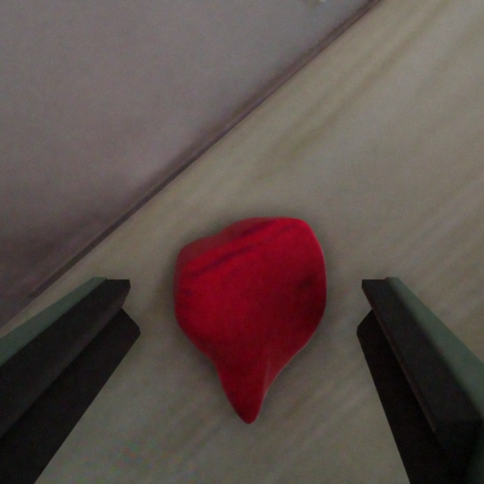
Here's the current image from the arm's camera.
Q1. State whether the spot at (328, 168) appears left or right of the gripper.
A1. right

Q2. Determine the axial distance between the fingertips and the spot at (467, 115). [centimetres]
A2. approx. 5.1 cm

Q3. Move the jaws to point at the spot at (467, 115): how far each way in centimetres?
A3. 9.7 cm to the right / 6.2 cm up

Q4. What vertical correction in the tool frame aligns the tool tip with the spot at (328, 168) in centimetres?
A4. 4.0 cm up

Q5. Depth to the spot at (328, 168), please. [centimetres]
A5. approx. 13.2 cm

